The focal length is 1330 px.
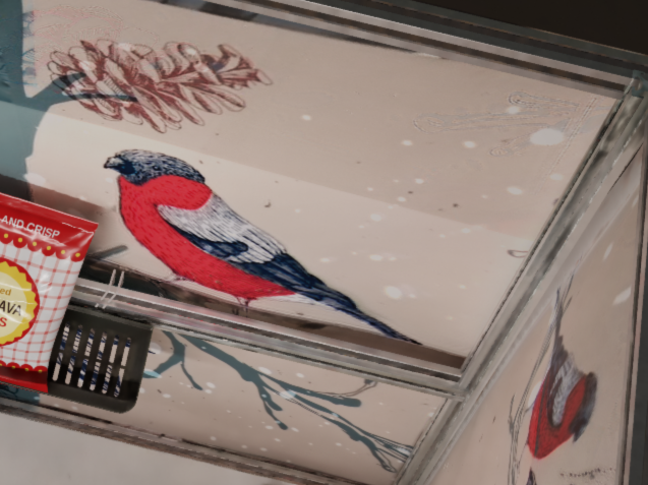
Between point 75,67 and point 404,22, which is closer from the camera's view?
point 404,22

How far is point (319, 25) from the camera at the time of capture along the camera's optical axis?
3.919ft

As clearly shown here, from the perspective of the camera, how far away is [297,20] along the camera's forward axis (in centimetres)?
119.4

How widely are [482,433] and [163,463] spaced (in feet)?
1.969

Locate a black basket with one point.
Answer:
(66, 389)

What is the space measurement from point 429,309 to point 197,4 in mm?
550

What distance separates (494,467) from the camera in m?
1.417

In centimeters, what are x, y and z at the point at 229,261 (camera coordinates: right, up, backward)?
(-11.5, -2.3, -161.4)

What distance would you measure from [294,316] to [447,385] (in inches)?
8.21

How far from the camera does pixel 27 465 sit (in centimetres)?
194.0

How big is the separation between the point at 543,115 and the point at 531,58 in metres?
0.121

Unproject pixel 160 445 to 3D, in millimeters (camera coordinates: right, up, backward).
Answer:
(-251, -313, -2024)

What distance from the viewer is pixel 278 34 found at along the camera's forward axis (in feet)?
4.152

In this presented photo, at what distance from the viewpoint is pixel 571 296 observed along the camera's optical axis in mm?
1397

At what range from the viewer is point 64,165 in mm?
1534

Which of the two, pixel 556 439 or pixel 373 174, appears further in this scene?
pixel 373 174

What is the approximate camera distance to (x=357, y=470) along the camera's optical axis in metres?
2.015

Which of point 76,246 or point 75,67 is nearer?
point 75,67
